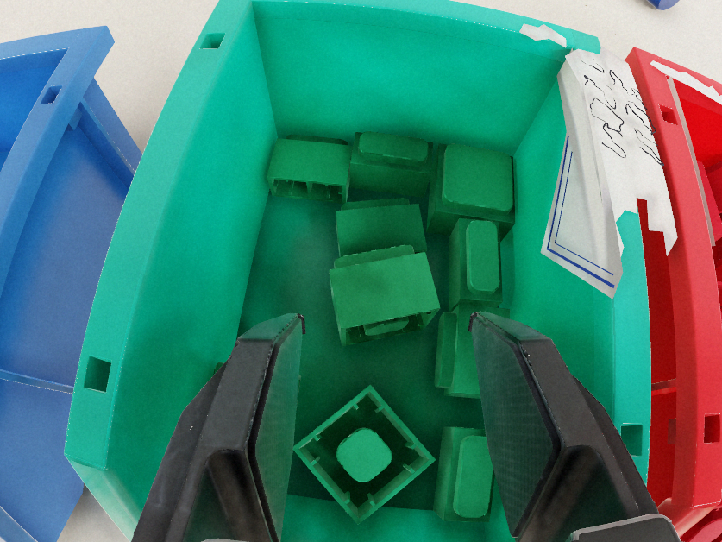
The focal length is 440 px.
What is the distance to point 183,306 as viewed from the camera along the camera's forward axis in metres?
0.105

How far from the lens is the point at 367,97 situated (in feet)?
0.491

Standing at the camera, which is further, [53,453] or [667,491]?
[53,453]

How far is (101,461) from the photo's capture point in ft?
0.227

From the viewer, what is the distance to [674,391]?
0.308 feet

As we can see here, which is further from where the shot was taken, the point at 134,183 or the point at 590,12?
the point at 590,12

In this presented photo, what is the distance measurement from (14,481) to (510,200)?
19.5 cm

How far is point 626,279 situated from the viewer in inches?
3.35

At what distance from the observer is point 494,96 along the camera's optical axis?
138 millimetres

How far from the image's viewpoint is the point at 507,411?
0.242ft

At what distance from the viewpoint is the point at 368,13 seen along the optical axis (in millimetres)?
114

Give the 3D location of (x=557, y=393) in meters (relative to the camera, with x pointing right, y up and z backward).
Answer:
(0.030, -0.018, -0.061)

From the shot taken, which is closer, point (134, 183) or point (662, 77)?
point (134, 183)

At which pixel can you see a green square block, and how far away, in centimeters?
[379,290], 13.4 centimeters

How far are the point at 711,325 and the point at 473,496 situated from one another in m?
0.084

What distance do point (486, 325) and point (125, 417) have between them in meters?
0.077

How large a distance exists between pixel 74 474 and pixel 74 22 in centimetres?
27.8

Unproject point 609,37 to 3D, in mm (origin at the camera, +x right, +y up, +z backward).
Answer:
(163, 156, -233)
